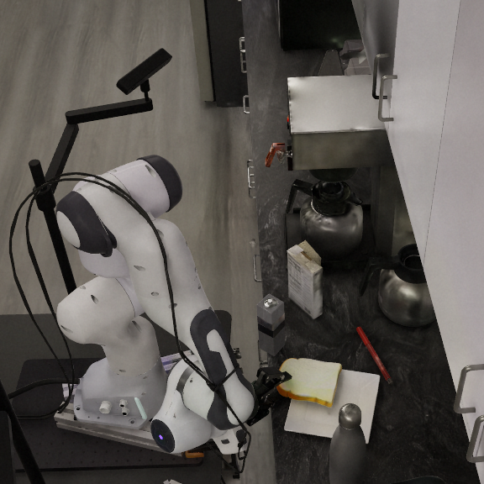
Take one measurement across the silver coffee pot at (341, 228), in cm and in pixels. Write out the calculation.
Real size ≈ 16.1 cm
Edges: (300, 218), (362, 221)
Size in pixels = sqrt((362 - 300)^2 + (221 - 218)^2) = 62 px
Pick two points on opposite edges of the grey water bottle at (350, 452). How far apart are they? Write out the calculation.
Real size ≈ 7.0 cm
Edges: (329, 452), (366, 452)
Size in pixels = 366 - 329 = 37 px
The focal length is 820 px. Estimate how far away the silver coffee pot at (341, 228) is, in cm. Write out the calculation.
Depth = focal length * real size / size in pixels = 820 * 16.1 / 62 = 212.9 cm
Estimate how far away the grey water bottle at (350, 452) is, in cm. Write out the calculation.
Depth = focal length * real size / size in pixels = 820 * 7.0 / 37 = 155.1 cm
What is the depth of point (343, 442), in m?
1.524
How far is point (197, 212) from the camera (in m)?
3.531
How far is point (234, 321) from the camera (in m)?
3.099
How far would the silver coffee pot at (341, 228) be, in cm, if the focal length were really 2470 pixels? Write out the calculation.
Depth = focal length * real size / size in pixels = 2470 * 16.1 / 62 = 641.4 cm
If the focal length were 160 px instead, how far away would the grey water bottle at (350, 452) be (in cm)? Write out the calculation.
Depth = focal length * real size / size in pixels = 160 * 7.0 / 37 = 30.3 cm
